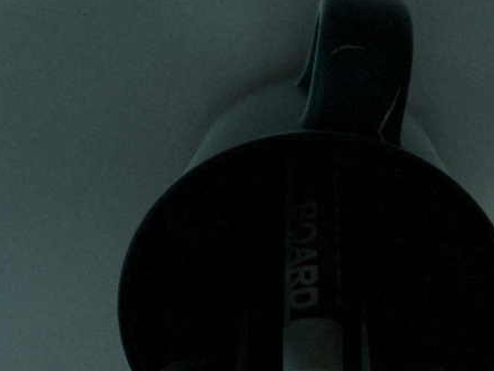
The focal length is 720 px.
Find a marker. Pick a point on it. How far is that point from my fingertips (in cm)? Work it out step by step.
Where the fingertips would meet: at (304, 326), depth ≈ 20.4 cm
Marker: at (313, 329), depth ≈ 20.5 cm
Forward = object depth − fingertip depth = 20.5 − 20.4 = 0.1 cm
Right of the fingertips ≈ 0.2 cm
Down from the fingertips ≈ 0.1 cm
Total distance = √(forward² + right² + down²) = √(0.1² + 0.2² + 0.1²) = 0.2 cm
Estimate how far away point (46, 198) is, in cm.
28.0
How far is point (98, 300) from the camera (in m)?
0.292
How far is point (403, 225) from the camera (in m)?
0.271
